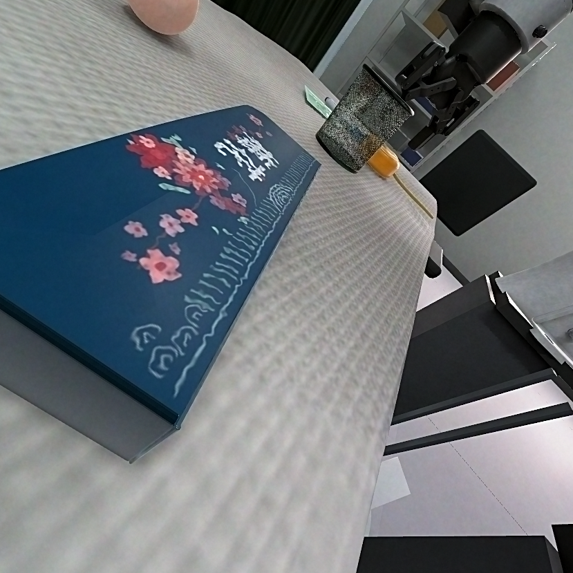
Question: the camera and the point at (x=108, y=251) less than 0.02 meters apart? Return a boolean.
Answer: false

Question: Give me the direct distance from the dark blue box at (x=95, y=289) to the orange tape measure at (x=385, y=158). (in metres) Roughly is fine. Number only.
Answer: 0.50

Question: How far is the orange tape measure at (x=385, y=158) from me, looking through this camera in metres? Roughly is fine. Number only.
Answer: 0.46

